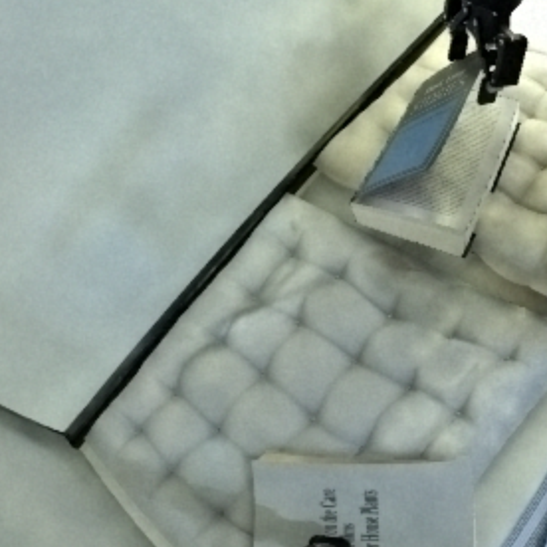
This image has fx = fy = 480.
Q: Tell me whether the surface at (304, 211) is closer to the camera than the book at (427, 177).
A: No
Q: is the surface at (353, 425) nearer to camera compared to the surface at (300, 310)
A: Yes
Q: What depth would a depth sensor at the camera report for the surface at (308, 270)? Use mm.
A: Around 565 millimetres.
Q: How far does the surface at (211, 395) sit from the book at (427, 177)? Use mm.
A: Straight line: 350 millimetres.
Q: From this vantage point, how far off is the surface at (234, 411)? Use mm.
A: 521 millimetres.
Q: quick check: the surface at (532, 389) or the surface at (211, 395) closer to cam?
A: Should be the surface at (532, 389).
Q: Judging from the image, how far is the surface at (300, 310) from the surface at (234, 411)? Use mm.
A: Around 138 millimetres.
